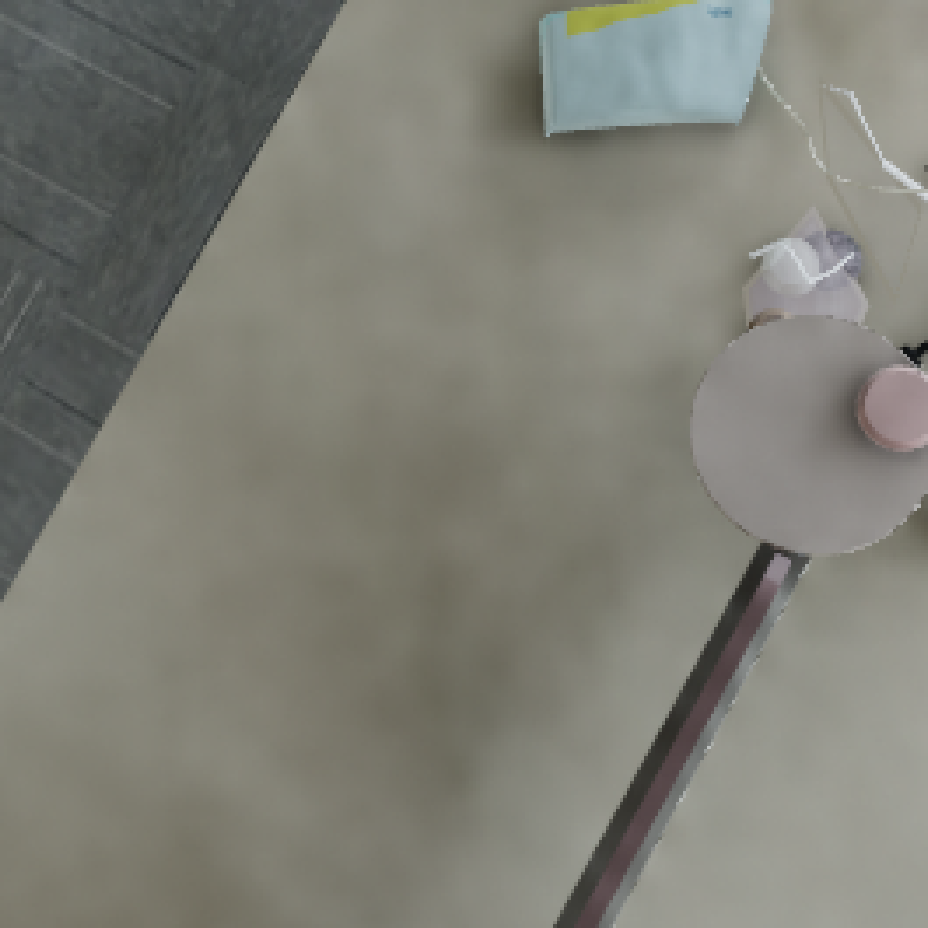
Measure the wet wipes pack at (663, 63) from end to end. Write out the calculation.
True size ≈ 19.2 cm
Edges: (542, 70), (759, 58)
Apparent size = √((759 - 542)² + (70 - 58)²) = 217 px
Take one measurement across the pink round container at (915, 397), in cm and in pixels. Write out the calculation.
True size ≈ 6.6 cm
Edges: (901, 367), (901, 450)
Apparent size = 450 - 367 = 83 px
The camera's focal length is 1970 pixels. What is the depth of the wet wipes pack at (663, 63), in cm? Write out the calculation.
Distance from the camera = focal length · true size / apparent size = 1970 · 19.2 / 217 = 174.3 cm
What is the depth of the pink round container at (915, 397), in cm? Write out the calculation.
Distance from the camera = focal length · true size / apparent size = 1970 · 6.6 / 83 = 156.7 cm
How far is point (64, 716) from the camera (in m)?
1.847
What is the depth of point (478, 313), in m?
1.836
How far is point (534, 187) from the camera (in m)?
1.850
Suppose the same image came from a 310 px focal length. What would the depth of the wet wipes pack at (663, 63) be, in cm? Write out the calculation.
Distance from the camera = focal length · true size / apparent size = 310 · 19.2 / 217 = 27.4 cm
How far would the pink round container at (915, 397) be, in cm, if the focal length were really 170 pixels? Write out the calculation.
Distance from the camera = focal length · true size / apparent size = 170 · 6.6 / 83 = 13.5 cm
